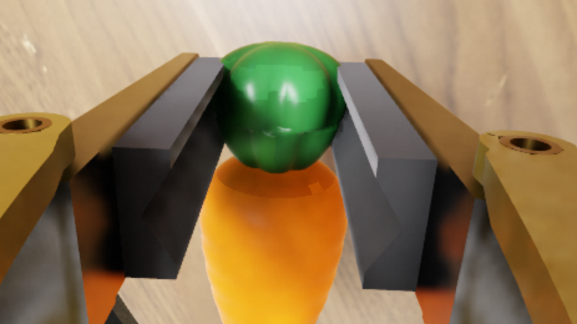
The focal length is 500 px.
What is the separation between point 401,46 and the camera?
19.5 cm

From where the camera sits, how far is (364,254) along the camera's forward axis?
0.074 m

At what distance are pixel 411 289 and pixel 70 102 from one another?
0.193 m

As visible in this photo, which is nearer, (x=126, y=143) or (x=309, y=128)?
(x=126, y=143)

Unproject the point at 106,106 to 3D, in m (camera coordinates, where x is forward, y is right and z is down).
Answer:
(0.078, -0.029, -0.009)

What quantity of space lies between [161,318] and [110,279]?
0.205 metres

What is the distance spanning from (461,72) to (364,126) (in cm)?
13.4

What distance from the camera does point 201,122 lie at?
0.112 m

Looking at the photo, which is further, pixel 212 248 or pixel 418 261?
pixel 212 248

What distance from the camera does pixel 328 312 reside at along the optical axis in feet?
0.790

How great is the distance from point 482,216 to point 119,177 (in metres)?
0.044

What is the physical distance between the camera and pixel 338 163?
10.9 centimetres

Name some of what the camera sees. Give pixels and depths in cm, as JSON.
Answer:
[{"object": "orange carrot", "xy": [294, 247], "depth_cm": 12.0}]

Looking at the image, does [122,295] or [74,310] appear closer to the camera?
[74,310]

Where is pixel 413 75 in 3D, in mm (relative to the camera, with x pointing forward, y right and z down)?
(198, 48, -34)

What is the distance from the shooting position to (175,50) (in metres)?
0.206

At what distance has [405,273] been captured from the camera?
0.071 metres

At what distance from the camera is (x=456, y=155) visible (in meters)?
0.064
